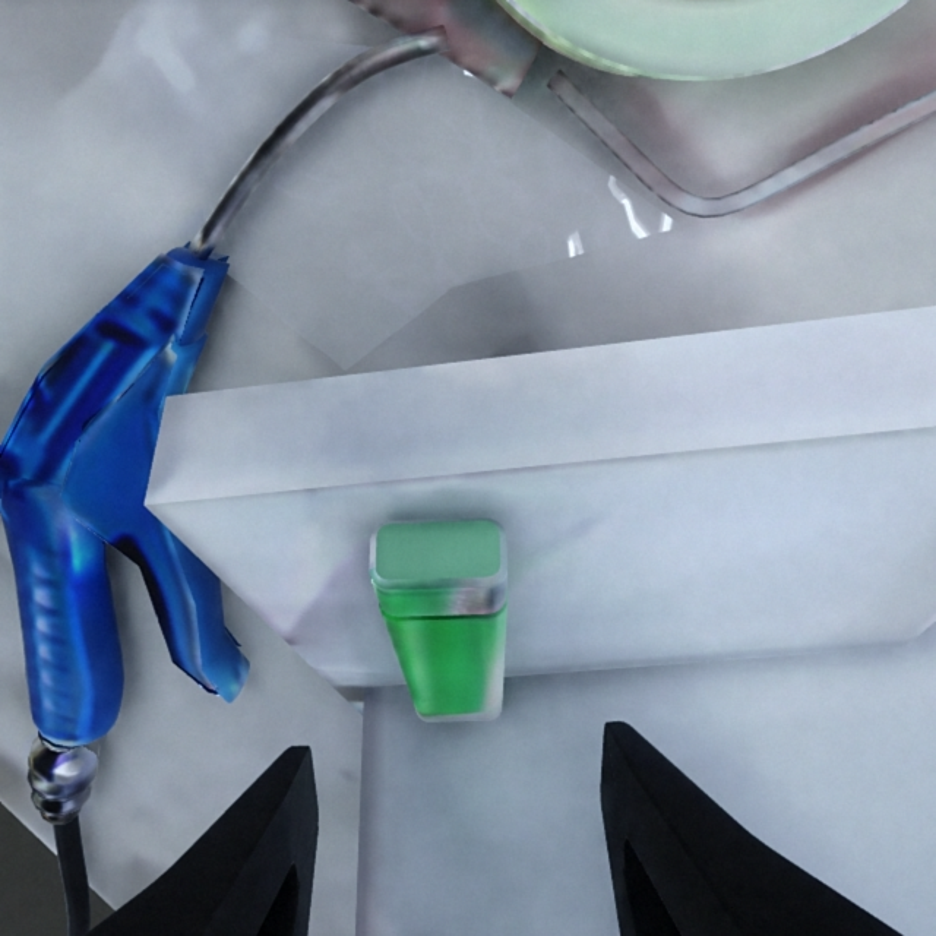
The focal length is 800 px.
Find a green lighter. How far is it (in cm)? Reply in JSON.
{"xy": [436, 603], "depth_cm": 11.7}
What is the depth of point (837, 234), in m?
0.210
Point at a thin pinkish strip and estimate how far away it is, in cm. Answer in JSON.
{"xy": [838, 152], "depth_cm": 19.3}
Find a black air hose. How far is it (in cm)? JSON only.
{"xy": [72, 865], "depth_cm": 32.4}
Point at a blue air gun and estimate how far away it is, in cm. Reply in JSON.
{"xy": [75, 663], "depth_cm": 25.9}
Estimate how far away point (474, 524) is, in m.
0.115
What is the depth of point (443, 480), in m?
0.107
